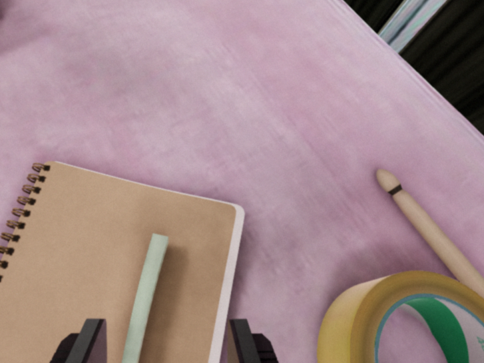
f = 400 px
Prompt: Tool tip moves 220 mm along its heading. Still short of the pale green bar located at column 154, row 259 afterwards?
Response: no

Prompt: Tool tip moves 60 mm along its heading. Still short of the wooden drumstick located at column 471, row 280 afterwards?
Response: yes

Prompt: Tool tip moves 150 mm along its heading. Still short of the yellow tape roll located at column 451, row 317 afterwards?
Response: no

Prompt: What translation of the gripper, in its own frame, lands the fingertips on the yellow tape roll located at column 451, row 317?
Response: right: 166 mm, down: 37 mm, forward: 90 mm

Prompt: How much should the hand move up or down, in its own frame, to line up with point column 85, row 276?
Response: down: 18 mm

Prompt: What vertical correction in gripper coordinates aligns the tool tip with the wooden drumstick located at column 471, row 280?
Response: down: 30 mm

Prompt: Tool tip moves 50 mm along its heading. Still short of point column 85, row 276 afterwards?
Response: yes

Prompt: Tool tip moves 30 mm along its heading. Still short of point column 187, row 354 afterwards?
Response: yes

